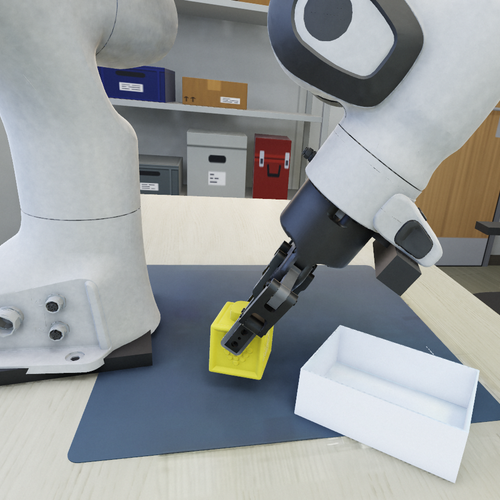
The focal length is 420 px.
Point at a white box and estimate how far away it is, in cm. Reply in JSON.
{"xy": [438, 391], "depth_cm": 42.3}
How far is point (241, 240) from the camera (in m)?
0.84
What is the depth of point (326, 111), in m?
1.92
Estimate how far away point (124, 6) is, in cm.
36.8
